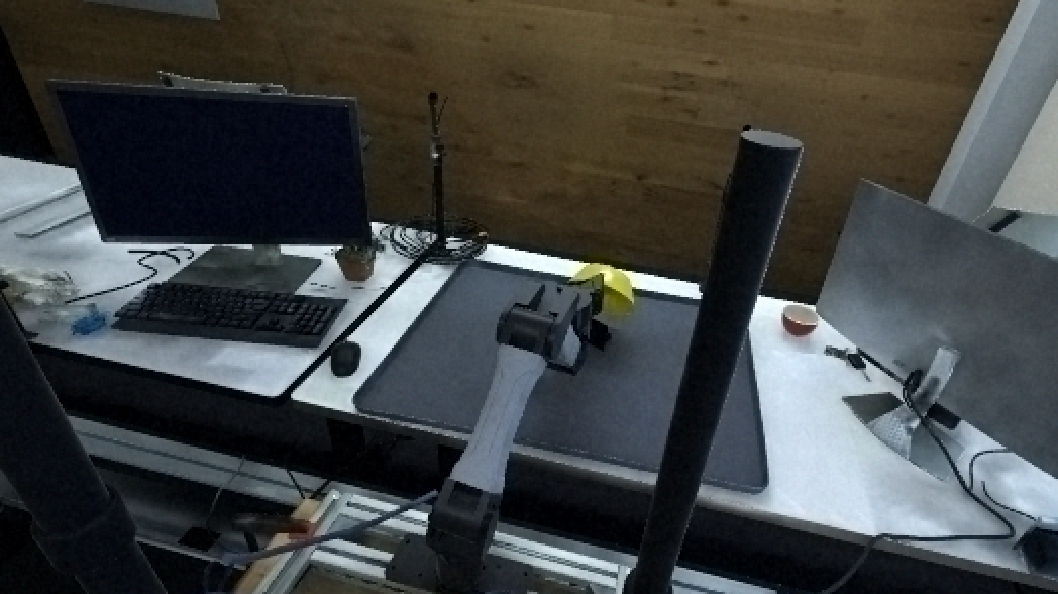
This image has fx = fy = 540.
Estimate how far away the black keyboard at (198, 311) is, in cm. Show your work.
True size: about 45.0 cm
Edges: (125, 304), (332, 324)
Apparent size = sqrt((332 - 125)^2 + (324 - 304)^2) = 208 px
Depth = focal length * true size / apparent size = 540 * 45.0 / 208 = 116.8 cm
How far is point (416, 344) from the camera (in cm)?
123.0
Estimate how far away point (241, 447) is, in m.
1.828
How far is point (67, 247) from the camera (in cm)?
140.6
